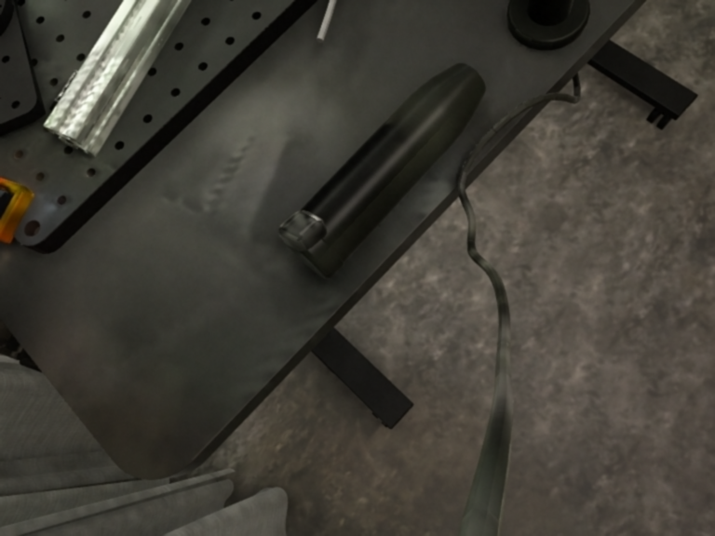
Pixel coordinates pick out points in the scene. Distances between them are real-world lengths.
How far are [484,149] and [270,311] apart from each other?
0.17 m

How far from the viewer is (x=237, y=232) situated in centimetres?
36.7

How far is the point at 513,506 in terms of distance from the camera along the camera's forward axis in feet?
3.84

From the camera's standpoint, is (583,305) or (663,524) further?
(583,305)

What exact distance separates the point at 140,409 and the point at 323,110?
0.22 metres

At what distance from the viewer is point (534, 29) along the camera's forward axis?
36.8cm

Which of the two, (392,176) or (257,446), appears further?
(257,446)

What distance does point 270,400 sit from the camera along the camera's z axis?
130.1cm

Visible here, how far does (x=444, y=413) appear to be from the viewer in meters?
1.24

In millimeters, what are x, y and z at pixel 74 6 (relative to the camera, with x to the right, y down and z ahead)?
(-203, -188, 419)

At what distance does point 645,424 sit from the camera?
3.879 ft

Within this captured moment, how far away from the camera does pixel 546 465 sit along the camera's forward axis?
1.18m

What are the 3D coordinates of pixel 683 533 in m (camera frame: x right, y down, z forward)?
(0.625, 0.509, 1.115)

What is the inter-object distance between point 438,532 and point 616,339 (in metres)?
0.55

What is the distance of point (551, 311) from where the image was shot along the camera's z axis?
50.30 inches

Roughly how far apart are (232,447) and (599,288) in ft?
2.88

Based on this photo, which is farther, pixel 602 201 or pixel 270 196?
pixel 602 201
